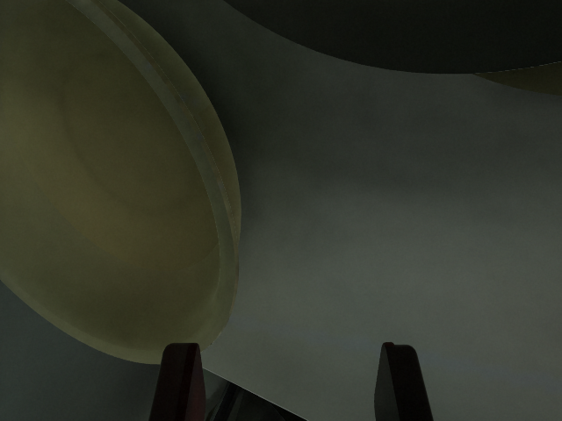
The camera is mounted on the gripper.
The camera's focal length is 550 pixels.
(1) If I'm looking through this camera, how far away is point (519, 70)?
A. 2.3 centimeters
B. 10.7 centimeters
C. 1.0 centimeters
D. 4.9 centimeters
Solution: B
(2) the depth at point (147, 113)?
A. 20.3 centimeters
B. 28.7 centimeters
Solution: A
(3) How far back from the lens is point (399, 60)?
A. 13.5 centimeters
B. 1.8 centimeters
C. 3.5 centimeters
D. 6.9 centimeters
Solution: D
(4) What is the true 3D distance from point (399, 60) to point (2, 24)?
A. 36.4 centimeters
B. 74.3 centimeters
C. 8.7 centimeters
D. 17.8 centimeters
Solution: D
